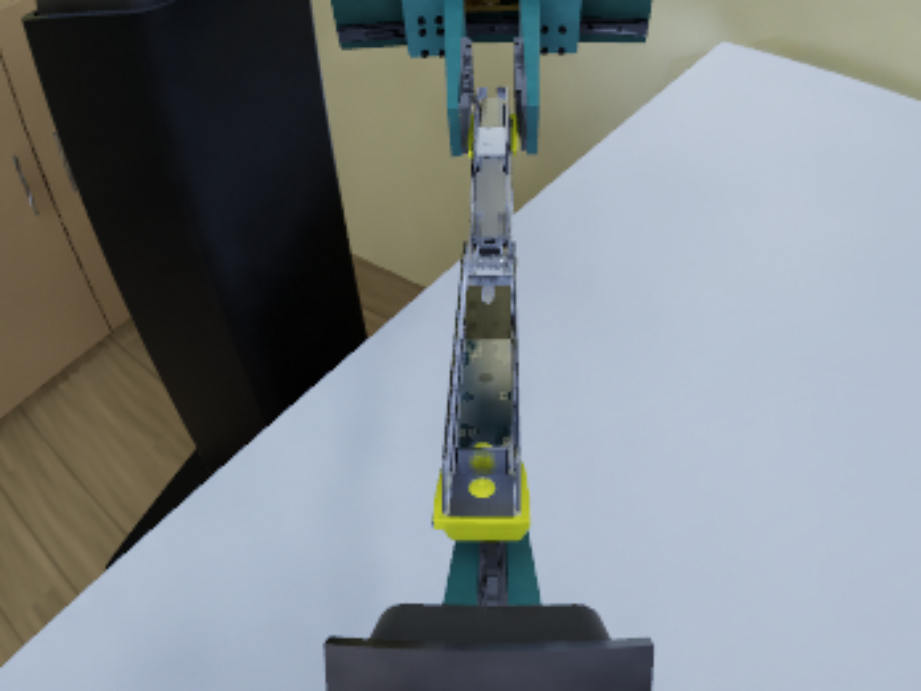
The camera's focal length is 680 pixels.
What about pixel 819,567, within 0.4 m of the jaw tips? Yes.
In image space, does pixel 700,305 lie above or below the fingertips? Above.
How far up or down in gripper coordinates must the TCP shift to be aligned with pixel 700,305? Down: 0.035 m.
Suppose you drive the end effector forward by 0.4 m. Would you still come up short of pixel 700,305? No.
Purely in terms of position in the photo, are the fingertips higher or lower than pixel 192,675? Higher.
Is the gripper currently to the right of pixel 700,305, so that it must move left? No.
